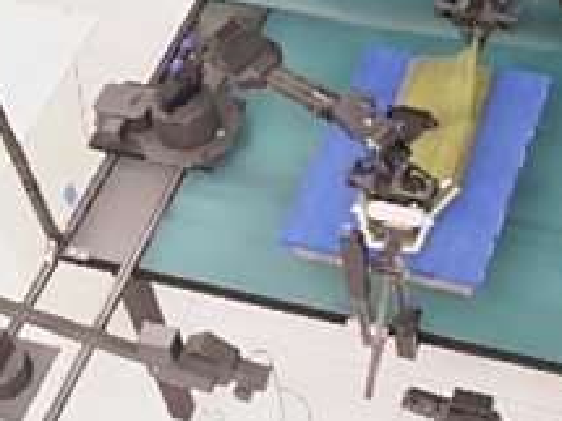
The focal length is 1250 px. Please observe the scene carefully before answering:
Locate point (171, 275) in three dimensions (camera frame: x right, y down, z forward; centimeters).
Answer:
(-19.9, 11.8, 227.2)

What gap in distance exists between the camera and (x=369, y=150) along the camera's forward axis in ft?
6.347

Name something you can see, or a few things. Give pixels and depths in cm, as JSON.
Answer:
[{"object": "board", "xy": [458, 231], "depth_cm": 215.1}]

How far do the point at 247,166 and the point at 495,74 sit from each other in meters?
0.502

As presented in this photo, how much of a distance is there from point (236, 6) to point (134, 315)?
0.699m

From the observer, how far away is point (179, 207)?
2.365 m

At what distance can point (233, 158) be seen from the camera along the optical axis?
2.426m

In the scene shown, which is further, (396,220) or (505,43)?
(505,43)

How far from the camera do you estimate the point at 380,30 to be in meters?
2.595

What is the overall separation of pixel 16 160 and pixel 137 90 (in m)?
0.415

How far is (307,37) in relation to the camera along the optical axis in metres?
2.612

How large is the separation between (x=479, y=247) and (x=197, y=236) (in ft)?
1.726

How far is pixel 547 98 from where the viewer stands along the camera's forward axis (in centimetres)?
241.2

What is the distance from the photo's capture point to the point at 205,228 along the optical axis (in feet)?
7.626

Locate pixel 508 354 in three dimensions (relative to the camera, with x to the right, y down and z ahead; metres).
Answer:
(0.374, 0.237, 2.073)

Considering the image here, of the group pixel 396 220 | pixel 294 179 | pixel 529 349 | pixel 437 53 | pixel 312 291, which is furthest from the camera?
pixel 437 53

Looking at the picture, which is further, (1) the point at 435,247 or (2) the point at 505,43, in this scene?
(2) the point at 505,43

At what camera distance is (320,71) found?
8.343ft
